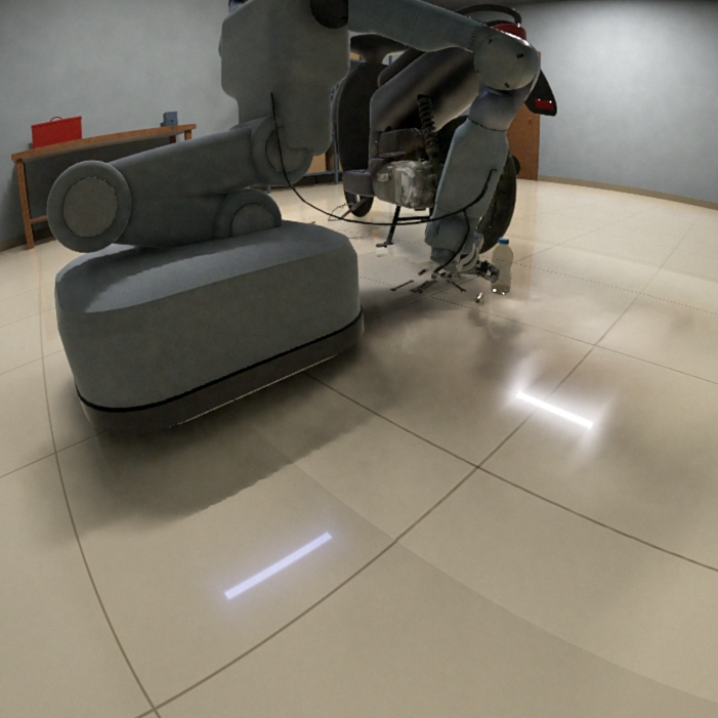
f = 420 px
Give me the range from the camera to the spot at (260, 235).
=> around 76.8 centimetres
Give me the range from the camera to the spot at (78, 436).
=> around 65.1 centimetres
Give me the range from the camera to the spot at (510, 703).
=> around 27.0 centimetres
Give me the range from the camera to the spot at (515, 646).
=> around 32.1 centimetres
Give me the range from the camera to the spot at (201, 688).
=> around 30.0 centimetres
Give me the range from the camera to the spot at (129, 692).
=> around 28.3 centimetres
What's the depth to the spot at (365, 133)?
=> around 199.2 centimetres
